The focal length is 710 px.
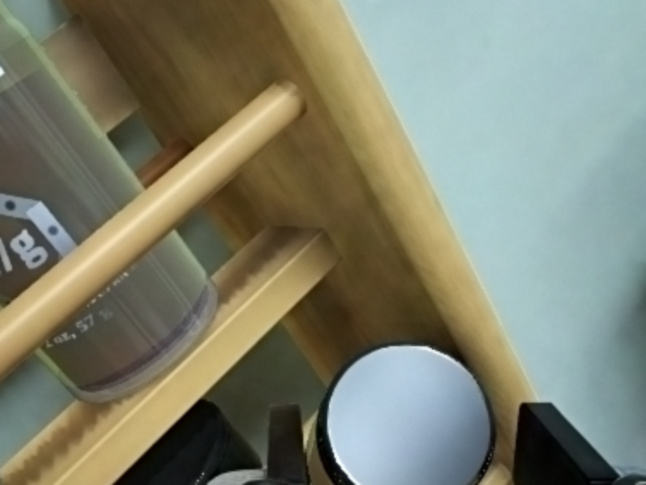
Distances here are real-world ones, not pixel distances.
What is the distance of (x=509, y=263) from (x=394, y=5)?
12.7 cm

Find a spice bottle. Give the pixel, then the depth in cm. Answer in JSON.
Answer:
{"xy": [21, 143], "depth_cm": 14.5}

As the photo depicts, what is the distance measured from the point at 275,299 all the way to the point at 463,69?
0.171 m

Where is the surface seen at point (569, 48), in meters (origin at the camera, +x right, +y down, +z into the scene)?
(0.115, -0.089, 0.352)

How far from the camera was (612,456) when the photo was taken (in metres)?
0.397

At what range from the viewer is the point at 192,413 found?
7.66 inches

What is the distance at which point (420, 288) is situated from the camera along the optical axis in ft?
0.579

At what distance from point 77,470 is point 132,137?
0.113 m

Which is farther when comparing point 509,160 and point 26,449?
point 509,160

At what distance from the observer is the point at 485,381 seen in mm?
187

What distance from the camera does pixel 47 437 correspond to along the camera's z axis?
0.172m

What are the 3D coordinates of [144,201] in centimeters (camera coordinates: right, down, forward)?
(-3.5, -0.8, 14.0)

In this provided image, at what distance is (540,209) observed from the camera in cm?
34.7

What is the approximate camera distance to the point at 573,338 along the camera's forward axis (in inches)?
14.52

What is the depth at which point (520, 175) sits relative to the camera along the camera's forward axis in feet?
1.106

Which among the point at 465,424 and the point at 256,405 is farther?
the point at 256,405

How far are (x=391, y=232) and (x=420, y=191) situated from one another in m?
0.012
